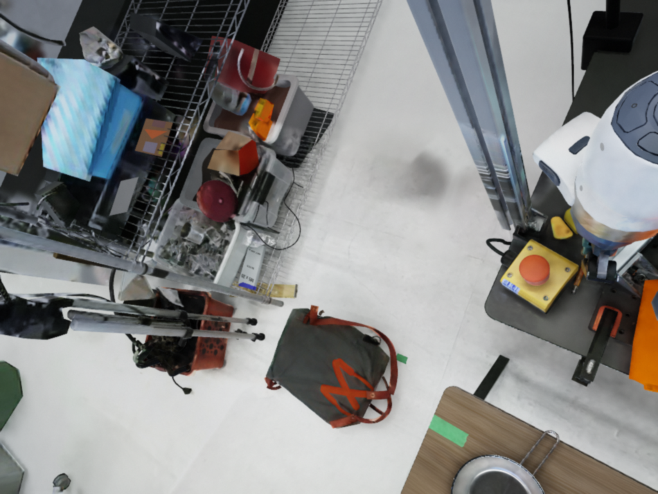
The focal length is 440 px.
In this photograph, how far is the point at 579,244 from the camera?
0.657 metres

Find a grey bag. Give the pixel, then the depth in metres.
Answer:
(308, 365), 1.480 metres

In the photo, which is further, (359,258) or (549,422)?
(359,258)

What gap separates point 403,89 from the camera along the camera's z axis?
176.0 cm

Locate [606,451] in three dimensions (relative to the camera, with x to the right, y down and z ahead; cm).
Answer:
(74.5, 54.8, 117.8)

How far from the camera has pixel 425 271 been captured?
1533 millimetres

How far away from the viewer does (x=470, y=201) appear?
1.520m

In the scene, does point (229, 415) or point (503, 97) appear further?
point (229, 415)

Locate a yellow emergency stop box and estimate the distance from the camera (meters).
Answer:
(548, 274), 0.580 meters

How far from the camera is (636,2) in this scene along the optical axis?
0.707 m

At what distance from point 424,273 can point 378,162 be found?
1.611 ft

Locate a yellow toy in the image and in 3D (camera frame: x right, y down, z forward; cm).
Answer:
(564,229), at (35.5, -2.6, 66.1)

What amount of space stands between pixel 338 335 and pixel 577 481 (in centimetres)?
91.3

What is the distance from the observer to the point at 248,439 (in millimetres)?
1694

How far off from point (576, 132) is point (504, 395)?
1.100 metres

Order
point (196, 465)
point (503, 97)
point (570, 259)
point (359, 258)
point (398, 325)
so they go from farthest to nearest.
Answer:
point (196, 465) > point (359, 258) > point (398, 325) > point (570, 259) > point (503, 97)

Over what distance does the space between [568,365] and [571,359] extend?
0.063 feet

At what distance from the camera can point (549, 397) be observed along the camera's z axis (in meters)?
1.268

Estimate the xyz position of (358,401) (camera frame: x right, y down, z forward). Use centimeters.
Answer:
(9.3, 49.1, 139.2)

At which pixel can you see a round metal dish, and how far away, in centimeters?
(494, 466), 67.0 centimeters

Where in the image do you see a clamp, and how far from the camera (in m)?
[611,324], 0.584 m

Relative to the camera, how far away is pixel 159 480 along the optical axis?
1.843 m
